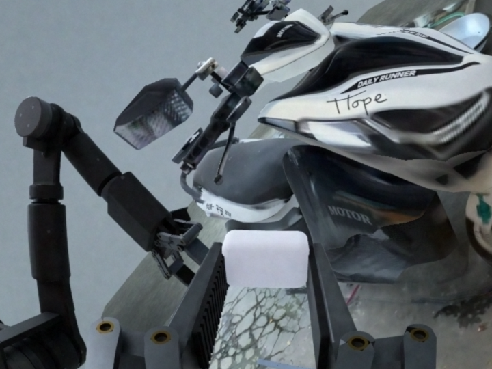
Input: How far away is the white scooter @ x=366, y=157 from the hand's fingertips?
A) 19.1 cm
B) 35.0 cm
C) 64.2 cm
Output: B) 35.0 cm
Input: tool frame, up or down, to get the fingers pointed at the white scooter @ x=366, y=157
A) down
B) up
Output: A) down
